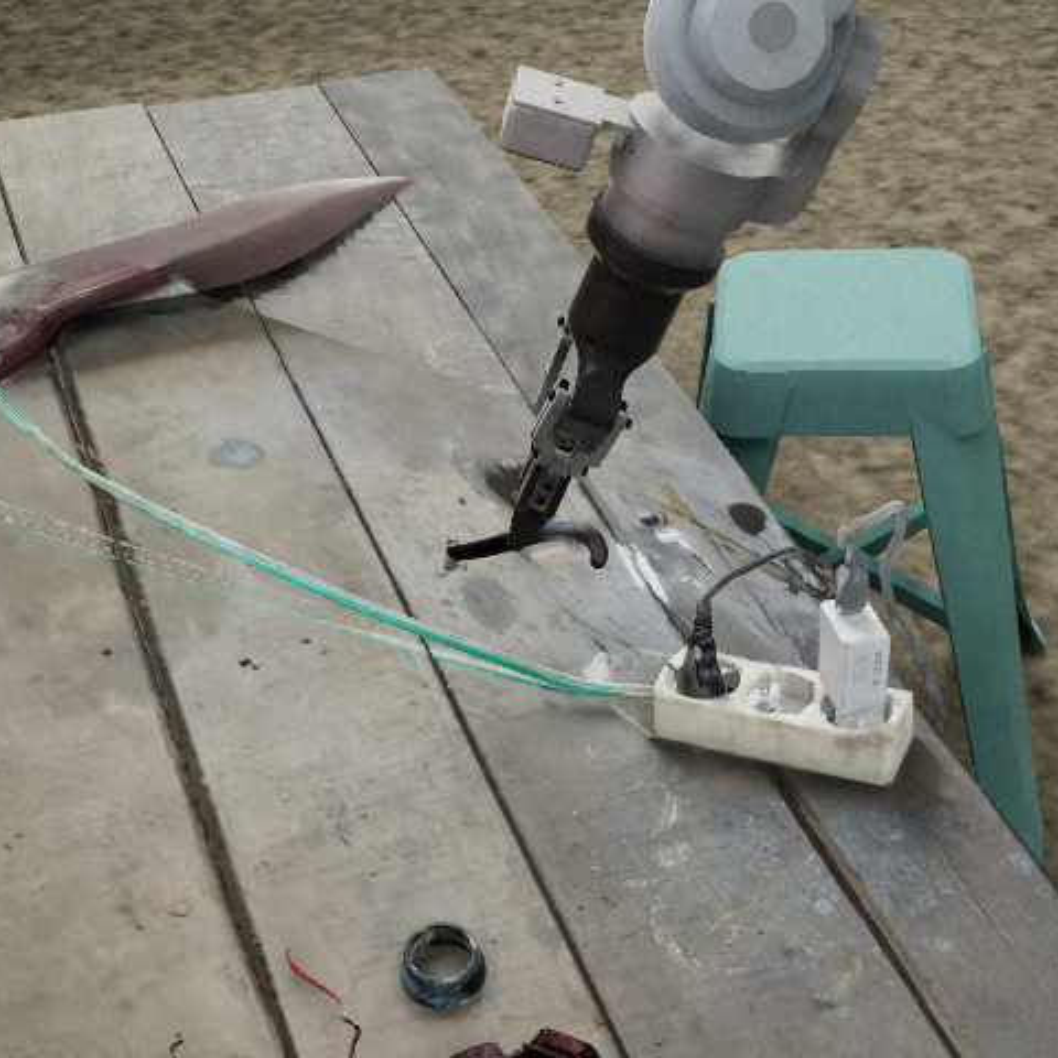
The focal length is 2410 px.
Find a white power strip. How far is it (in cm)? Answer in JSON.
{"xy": [757, 691], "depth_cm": 129.2}
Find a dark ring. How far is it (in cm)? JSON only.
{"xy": [435, 990], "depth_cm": 112.5}
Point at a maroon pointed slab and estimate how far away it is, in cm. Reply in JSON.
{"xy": [212, 258], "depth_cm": 174.3}
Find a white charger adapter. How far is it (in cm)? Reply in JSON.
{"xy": [856, 682], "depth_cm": 123.0}
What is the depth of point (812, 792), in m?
1.248
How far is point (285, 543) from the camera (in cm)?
147.8
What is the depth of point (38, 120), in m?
2.071
